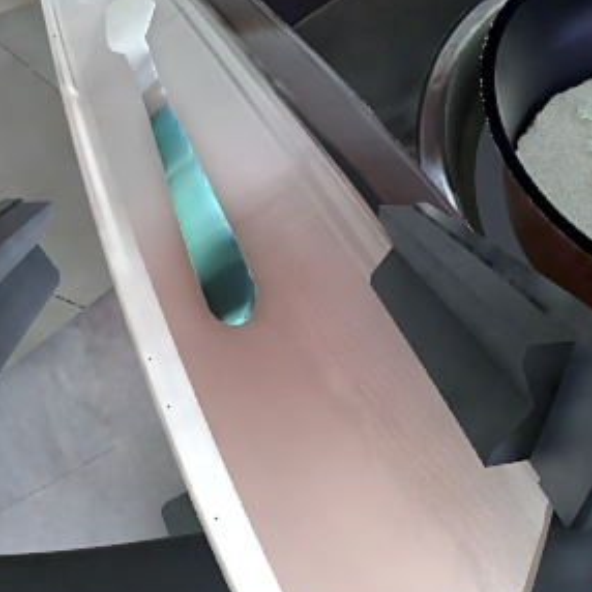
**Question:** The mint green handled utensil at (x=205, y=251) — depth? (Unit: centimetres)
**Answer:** Around 18.3 centimetres

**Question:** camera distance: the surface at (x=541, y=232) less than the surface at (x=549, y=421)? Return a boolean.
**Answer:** False

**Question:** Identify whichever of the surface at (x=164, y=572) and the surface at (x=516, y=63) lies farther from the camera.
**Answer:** The surface at (x=164, y=572)

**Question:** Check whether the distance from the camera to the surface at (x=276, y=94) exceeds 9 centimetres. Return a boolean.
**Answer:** True

